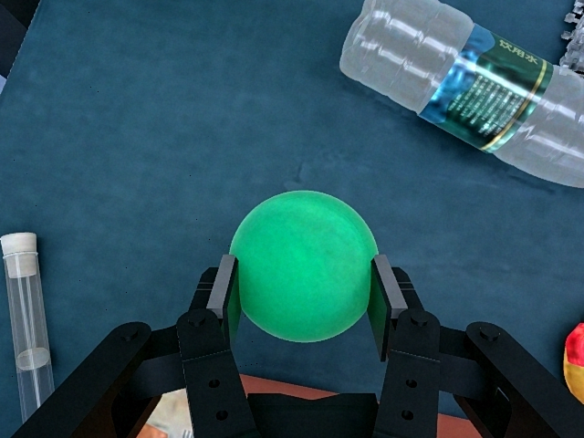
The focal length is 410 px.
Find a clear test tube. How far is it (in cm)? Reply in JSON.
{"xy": [32, 385], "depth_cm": 25.1}
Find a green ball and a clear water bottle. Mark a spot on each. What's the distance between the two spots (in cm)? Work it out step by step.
Green ball: at (280, 286), depth ≈ 14.4 cm
Clear water bottle: at (430, 78), depth ≈ 24.6 cm
Gap across the image ≈ 13.8 cm
Depth gap = 24.6 - 14.4 = 10.2 cm
Straight-line distance = √(gap across the image² + depth gap²) = √(13.8² + 10.2²) = 17.2 cm
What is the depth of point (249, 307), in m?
0.15
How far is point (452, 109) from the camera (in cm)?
25.2
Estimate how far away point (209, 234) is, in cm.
28.5
